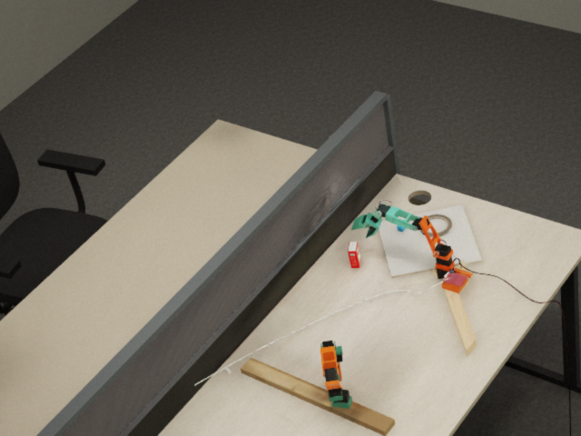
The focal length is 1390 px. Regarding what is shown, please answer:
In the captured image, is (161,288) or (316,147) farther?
(316,147)

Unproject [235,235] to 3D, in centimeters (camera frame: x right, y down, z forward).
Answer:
(-16.4, 5.3, 414.6)

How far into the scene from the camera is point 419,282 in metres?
4.369

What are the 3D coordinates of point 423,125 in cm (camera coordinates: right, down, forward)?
(59.6, -41.3, 620.7)

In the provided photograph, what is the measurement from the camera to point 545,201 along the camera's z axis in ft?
18.677

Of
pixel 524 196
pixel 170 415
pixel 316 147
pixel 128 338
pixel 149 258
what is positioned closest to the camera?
pixel 170 415

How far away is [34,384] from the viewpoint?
428.1 cm

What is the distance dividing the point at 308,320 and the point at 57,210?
1447 mm

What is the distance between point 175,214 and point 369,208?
2.223 feet

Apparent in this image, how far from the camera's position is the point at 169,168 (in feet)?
16.486

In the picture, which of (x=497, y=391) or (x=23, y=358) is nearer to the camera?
(x=23, y=358)

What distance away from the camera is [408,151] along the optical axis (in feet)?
19.956

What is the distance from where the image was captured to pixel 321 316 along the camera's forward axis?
4320 millimetres

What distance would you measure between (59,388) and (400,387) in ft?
3.453

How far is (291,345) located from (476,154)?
2035 mm

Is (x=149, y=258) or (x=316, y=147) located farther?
(x=316, y=147)

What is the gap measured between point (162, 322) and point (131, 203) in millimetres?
1076

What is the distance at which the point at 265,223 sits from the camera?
13.774ft

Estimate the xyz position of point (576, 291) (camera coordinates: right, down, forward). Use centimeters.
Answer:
(94.5, 24.2, 458.7)

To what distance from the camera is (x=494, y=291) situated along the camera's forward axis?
429.1cm

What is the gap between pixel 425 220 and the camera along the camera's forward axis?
424.7 cm

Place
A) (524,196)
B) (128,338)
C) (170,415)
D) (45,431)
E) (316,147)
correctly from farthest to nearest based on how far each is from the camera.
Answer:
(316,147) > (524,196) > (128,338) > (170,415) > (45,431)

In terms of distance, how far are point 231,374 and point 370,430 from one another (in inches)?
19.50
